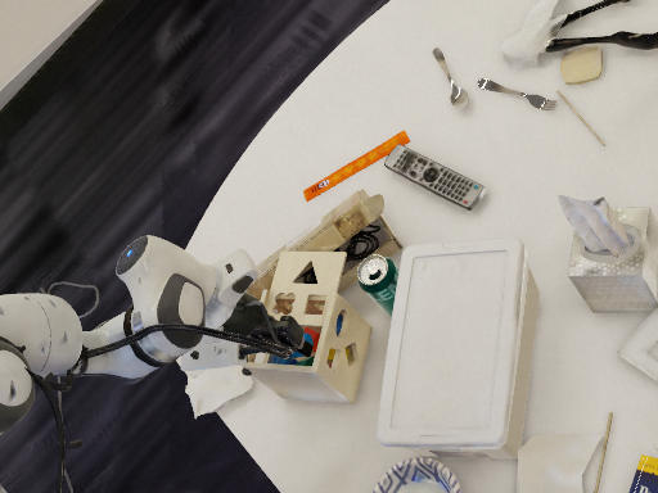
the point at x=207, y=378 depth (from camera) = 2.26 meters.
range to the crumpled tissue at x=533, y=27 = 2.25 meters.
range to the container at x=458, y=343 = 1.93 meters.
